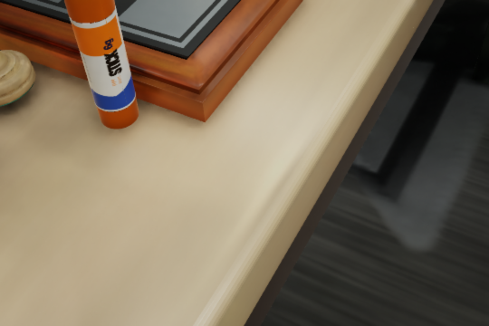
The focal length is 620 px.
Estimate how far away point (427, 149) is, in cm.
157.0
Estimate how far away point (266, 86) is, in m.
0.31
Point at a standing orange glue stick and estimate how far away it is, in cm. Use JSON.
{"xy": [98, 63], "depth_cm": 26.6}
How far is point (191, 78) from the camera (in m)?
0.29
